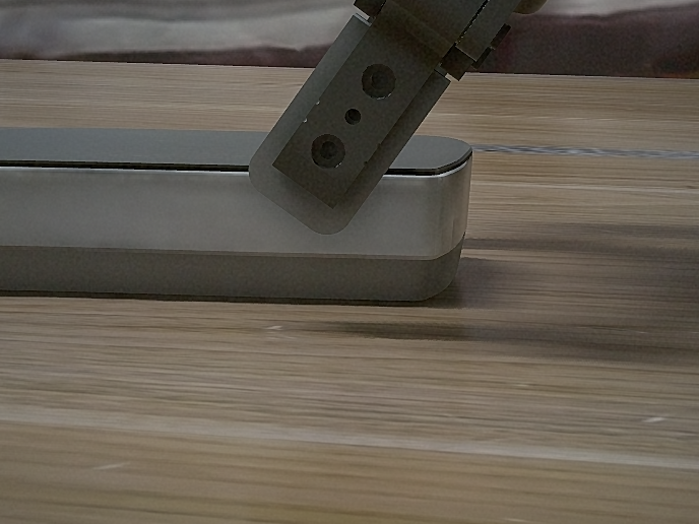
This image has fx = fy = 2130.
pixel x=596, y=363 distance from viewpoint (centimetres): 38.1
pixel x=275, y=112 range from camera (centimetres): 78.0
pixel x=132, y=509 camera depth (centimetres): 29.1
